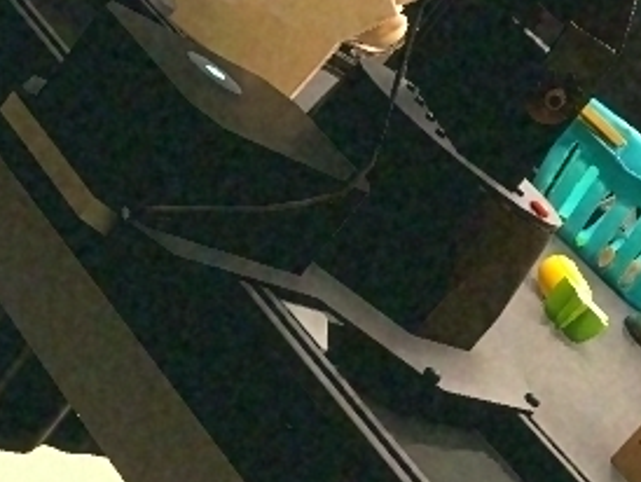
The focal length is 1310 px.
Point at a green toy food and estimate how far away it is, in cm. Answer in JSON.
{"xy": [583, 314], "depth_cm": 93.4}
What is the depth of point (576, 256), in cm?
132.9
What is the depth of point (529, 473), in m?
0.599
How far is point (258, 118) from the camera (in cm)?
49.9
